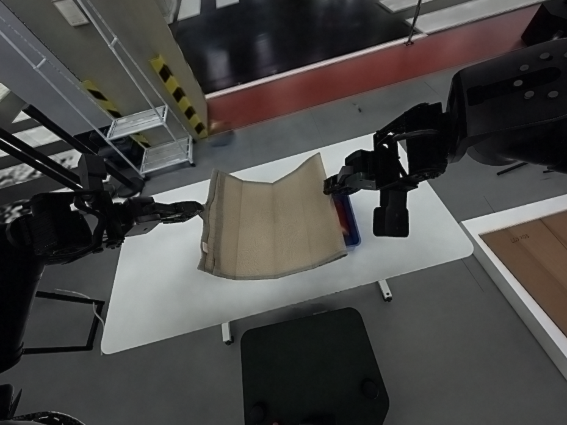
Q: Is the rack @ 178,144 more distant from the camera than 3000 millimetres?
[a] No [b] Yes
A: [a] No
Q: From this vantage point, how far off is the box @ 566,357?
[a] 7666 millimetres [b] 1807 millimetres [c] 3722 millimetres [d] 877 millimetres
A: [d] 877 millimetres
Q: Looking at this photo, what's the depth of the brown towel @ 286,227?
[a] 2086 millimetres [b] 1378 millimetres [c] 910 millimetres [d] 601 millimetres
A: [d] 601 millimetres
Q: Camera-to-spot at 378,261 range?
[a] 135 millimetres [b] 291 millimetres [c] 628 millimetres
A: [c] 628 millimetres
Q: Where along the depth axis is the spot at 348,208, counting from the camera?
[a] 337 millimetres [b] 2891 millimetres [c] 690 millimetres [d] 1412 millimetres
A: [c] 690 millimetres
